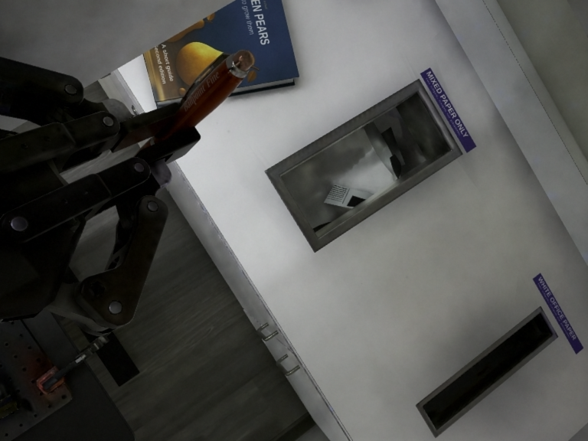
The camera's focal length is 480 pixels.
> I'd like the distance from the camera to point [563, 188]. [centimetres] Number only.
89.1
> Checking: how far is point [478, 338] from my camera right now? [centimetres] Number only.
88.0
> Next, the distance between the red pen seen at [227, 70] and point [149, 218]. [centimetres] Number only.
7.2
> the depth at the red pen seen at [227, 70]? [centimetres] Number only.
20.2
